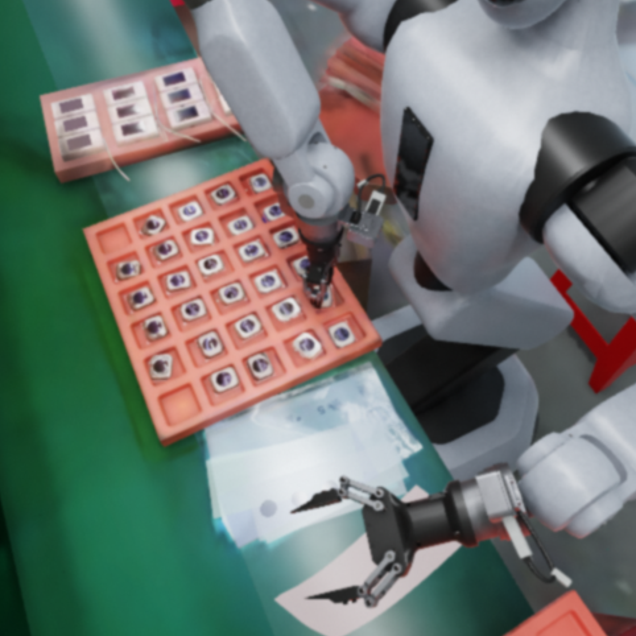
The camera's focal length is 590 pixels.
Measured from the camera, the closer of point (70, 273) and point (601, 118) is point (601, 118).
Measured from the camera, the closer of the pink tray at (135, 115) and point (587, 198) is point (587, 198).
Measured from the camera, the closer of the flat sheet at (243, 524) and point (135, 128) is the flat sheet at (243, 524).
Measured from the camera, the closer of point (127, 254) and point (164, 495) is point (164, 495).
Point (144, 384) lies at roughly 97 cm from the camera.
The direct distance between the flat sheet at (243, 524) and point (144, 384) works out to 28 cm.
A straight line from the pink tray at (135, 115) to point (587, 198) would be 99 cm long.
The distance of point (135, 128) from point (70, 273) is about 34 cm.
